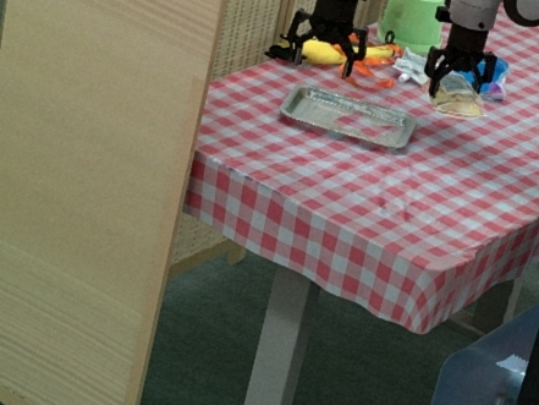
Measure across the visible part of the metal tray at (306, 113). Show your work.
Real span ≈ 25.6 cm
Edges: (286, 99), (410, 136)
Span in the image = √((410 - 286)² + (136 - 99)²) = 129 px
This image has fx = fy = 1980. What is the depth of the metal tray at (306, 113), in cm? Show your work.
Depth = focal length · real span / span in the image = 1980 · 25.6 / 129 = 392.9 cm
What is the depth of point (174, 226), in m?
3.638
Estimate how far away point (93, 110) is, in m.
3.684
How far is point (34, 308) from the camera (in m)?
3.876
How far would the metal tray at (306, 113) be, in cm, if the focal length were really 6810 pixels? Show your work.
Depth = focal length · real span / span in the image = 6810 · 25.6 / 129 = 1351.4 cm
